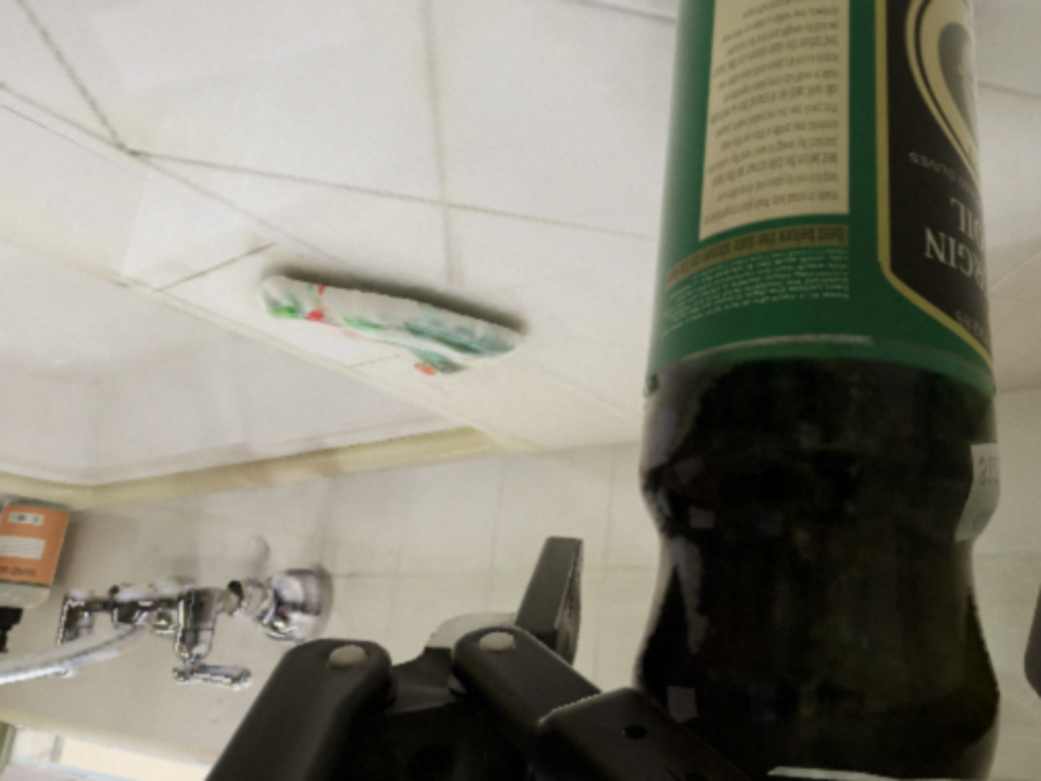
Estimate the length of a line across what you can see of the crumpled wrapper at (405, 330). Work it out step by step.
True span ≈ 11.0 cm
Edge pixels: (257, 287), (500, 358)
Apparent span = √((500 - 257)² + (358 - 287)²) = 253 px
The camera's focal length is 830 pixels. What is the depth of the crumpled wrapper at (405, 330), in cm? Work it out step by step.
Depth = focal length × true span / apparent span = 830 × 11.0 / 253 = 36.1 cm
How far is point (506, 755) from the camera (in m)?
0.109
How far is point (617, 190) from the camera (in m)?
0.289
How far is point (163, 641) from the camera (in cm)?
86.6
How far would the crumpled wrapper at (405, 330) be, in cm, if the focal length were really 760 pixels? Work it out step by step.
Depth = focal length × true span / apparent span = 760 × 11.0 / 253 = 33.0 cm
